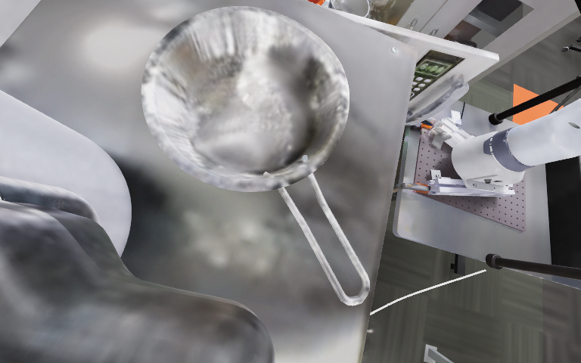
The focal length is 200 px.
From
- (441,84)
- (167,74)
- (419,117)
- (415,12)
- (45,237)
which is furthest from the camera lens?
(415,12)

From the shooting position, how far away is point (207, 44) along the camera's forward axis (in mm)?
143

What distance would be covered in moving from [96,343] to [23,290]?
1.6 centimetres

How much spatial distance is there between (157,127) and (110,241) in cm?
7.4

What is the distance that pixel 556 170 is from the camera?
0.775m

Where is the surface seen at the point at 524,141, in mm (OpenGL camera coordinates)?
(570, 98, -493)

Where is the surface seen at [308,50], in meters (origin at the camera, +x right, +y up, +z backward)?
(0.013, 0.095, -0.146)

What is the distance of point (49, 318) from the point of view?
3.4 cm

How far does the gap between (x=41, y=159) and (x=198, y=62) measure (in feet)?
0.359

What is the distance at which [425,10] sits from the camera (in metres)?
0.919

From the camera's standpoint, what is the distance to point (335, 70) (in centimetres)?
13.9

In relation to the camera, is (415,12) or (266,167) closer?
(266,167)

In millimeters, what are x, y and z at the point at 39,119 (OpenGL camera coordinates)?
(-100, 25, -81)

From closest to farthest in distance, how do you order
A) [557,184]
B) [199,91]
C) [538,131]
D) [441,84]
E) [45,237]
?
[45,237], [199,91], [441,84], [538,131], [557,184]

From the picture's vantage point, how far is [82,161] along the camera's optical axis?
9.0 centimetres

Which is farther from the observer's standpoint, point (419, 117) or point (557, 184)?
point (557, 184)

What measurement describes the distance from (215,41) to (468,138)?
84.3 centimetres

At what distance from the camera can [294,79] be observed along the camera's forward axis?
0.526 ft

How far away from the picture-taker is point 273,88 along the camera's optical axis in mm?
157

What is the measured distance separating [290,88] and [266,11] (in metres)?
0.051

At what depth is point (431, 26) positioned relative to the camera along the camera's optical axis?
97.0cm

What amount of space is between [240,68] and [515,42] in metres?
1.421
